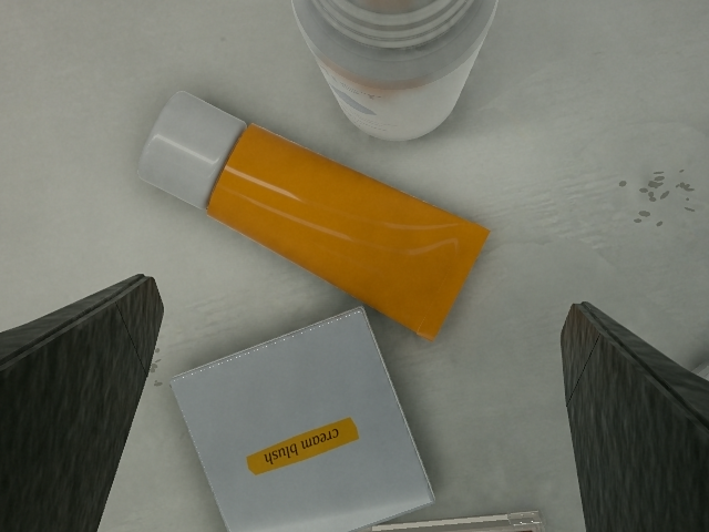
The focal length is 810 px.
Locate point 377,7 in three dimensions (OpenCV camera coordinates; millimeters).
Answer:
(4, -45, 143)

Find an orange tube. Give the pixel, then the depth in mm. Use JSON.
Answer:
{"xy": [300, 184], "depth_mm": 267}

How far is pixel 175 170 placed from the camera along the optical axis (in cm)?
26.6

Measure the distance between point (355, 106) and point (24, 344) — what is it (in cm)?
13.7

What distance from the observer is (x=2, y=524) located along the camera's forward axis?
0.325 feet

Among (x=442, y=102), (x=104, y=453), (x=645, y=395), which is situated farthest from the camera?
(x=442, y=102)

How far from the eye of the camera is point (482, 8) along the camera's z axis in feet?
0.532

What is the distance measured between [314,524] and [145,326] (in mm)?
157

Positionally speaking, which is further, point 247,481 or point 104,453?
point 247,481

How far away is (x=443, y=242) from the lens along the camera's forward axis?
0.277m

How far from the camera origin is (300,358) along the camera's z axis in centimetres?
27.6

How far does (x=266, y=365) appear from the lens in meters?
0.277

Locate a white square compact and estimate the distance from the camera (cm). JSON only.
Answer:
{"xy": [308, 466], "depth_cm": 27.8}

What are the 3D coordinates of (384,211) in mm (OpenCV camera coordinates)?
(10, -18, 272)

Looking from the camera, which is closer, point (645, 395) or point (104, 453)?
point (645, 395)

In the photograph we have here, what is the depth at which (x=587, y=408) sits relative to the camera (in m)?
0.130

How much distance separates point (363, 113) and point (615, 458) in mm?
136

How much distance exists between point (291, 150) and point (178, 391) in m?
0.091

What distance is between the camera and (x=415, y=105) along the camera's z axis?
20.4 cm
